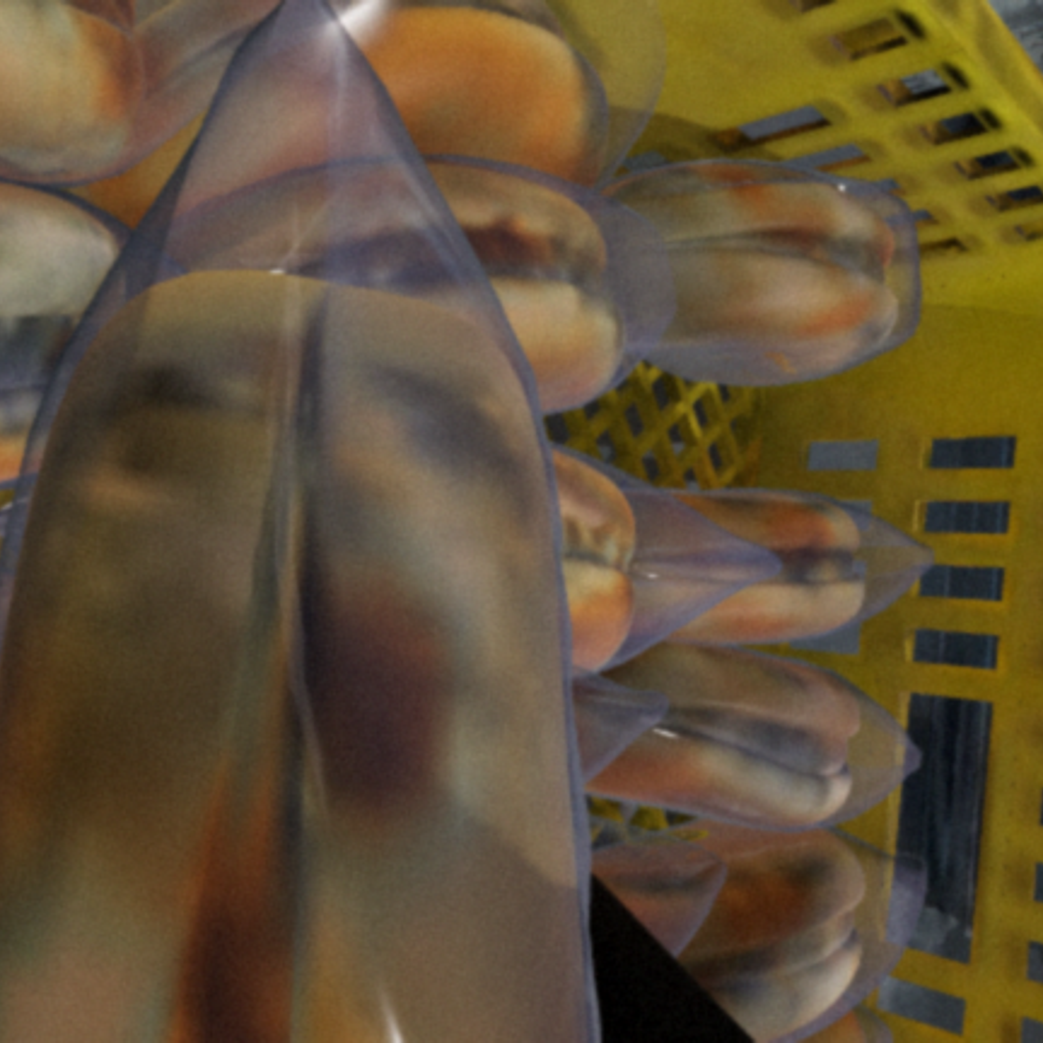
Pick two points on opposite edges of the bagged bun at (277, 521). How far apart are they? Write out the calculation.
True size ≈ 4.1 cm
Edge pixels: (7, 521), (561, 521)
Apparent size = 561 − 7 = 554 px
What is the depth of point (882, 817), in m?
0.427
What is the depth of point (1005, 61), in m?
0.294
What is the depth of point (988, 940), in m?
0.394
